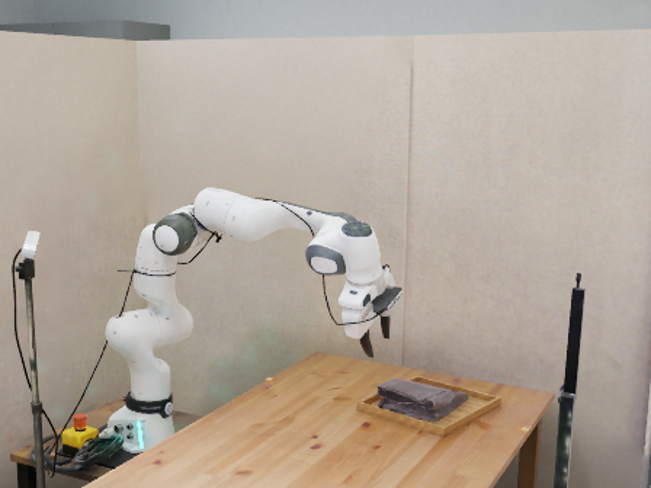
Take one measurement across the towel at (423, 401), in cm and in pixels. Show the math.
True size ≈ 20.5 cm
Edge pixels: (377, 391), (456, 409)
Size in the image = sqrt((456 - 377)^2 + (409 - 391)^2) = 81 px
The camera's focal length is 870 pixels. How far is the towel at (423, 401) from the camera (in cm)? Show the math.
Distance = focal length * true size / size in the image = 870 * 20.5 / 81 = 220.2 cm
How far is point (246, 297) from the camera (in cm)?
288.6
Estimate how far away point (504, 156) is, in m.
2.424
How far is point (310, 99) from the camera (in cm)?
267.1
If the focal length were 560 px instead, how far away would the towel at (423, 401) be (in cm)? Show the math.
Distance = focal length * true size / size in the image = 560 * 20.5 / 81 = 141.7 cm
